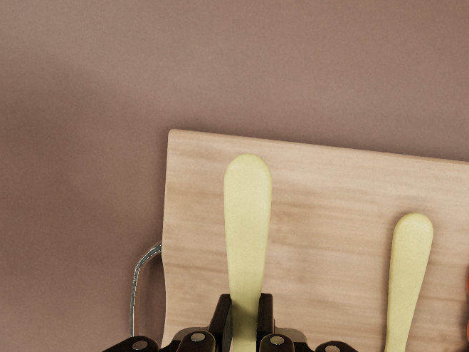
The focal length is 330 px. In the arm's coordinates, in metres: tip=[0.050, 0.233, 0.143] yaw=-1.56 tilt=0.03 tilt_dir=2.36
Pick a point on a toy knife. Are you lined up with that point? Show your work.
Toy knife: pixel (409, 274)
Spot straight below the gripper: (253, 276)
Error right in the image ≈ 0.092 m
Error up in the image ≈ 0.009 m
Image right, in the arm's axes = (cos(yaw), sin(yaw)) = (cos(-1.56), sin(-1.56)) = (0.011, -1.000)
Image up, in the arm's axes = (-sin(yaw), cos(yaw)) = (1.000, 0.011)
Move = error right · image right + error up · image up = 0.092 · (0.011, -1.000) + 0.009 · (1.000, 0.011) = (0.010, -0.092) m
Goal = tip + move = (0.050, 0.233) + (0.010, -0.092) = (0.060, 0.141) m
Length of the move = √(0.010² + (-0.092)²) = 0.093 m
Lined up (within 0.02 m)? 0.093 ≥ 0.02, so no
